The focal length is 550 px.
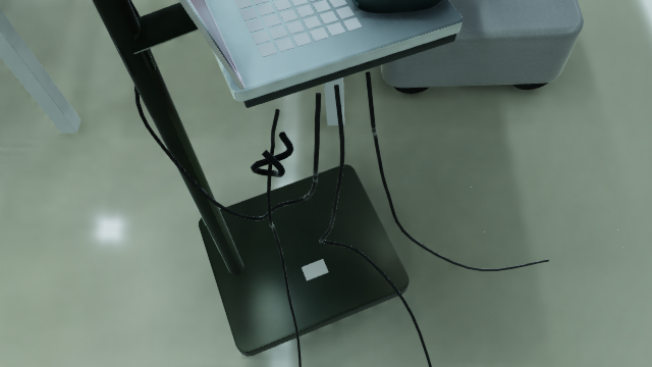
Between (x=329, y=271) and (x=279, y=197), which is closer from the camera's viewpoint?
(x=329, y=271)

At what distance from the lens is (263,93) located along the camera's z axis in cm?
52.6

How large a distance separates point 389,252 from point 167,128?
659 mm

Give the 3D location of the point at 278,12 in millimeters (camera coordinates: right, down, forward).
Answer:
(-49, -177, 568)

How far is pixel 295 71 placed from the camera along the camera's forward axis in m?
0.525

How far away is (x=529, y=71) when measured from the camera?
151.2cm

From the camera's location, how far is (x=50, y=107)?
4.925 ft

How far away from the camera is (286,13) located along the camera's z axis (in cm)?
56.6

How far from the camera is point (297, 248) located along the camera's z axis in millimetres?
1269

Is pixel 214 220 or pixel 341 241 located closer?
pixel 214 220

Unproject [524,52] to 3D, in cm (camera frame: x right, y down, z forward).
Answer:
(52.5, -34.7, 144.7)

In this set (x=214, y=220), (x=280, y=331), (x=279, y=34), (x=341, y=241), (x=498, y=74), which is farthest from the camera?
(x=498, y=74)

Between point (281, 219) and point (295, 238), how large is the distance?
6.0 cm

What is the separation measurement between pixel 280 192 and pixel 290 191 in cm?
2.5

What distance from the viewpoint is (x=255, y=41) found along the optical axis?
1.789 ft

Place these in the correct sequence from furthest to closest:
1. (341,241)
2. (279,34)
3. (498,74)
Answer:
(498,74), (341,241), (279,34)

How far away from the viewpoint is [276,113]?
1.756 feet

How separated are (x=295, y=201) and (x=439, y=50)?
35.58 inches

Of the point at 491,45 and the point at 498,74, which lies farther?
the point at 498,74

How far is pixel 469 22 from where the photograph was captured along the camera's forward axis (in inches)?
55.76

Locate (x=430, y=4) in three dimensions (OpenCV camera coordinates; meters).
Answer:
(0.107, -0.184, 0.561)

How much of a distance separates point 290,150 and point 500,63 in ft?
3.526

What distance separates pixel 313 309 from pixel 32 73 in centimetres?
92.5
